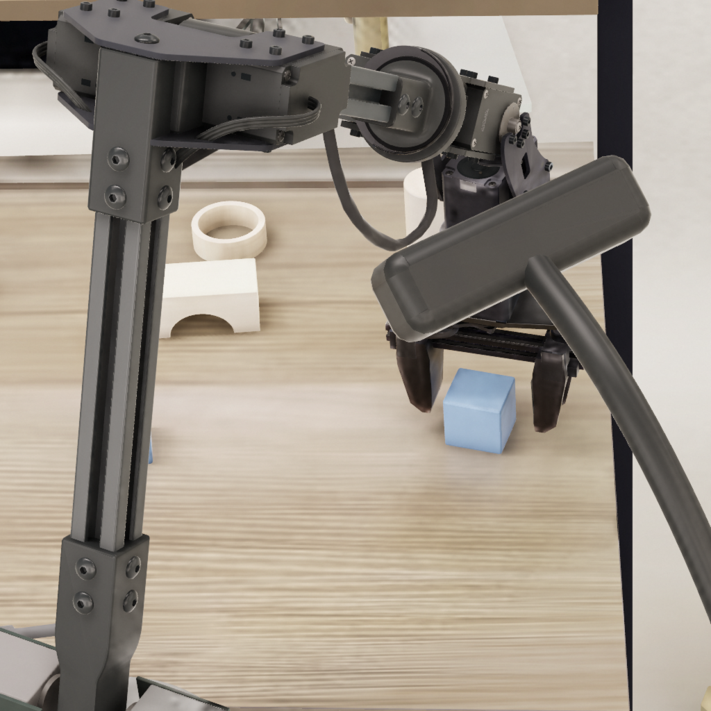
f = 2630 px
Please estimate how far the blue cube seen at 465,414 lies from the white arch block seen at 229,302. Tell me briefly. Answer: They're about 16 cm apart.
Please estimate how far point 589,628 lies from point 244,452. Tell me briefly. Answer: They're about 21 cm apart.
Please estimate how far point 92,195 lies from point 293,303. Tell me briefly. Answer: They're about 47 cm apart.
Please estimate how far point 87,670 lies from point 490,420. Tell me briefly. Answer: They're about 35 cm apart.
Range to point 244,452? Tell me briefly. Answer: Maybe 131 cm.
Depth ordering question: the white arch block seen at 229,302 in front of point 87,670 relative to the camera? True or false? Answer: False
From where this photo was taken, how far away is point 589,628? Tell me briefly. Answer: 120 cm.
